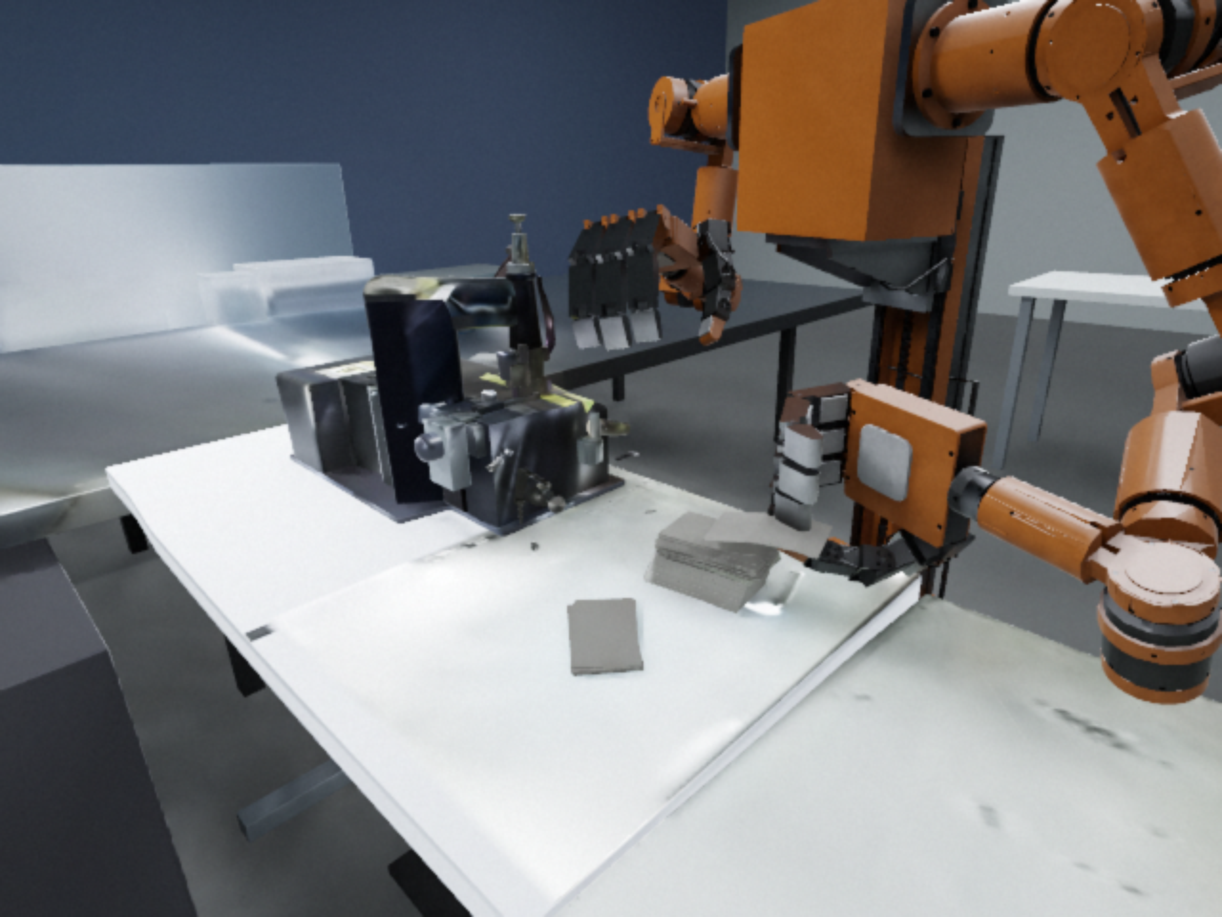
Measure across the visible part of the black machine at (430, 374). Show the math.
Actual span: about 34.2 cm
Endpoints: (388, 275), (500, 536)
Span in pixels = sqrt((500 - 388)^2 + (536 - 275)^2) = 284 px
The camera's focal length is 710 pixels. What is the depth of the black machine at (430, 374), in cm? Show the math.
Distance from the camera = focal length * actual span / span in pixels = 710 * 34.2 / 284 = 85.5 cm
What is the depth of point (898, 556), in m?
0.669
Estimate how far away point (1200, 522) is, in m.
0.535
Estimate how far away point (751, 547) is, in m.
0.688
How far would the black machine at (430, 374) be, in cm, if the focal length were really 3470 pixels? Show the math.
Distance from the camera = focal length * actual span / span in pixels = 3470 * 34.2 / 284 = 417.9 cm
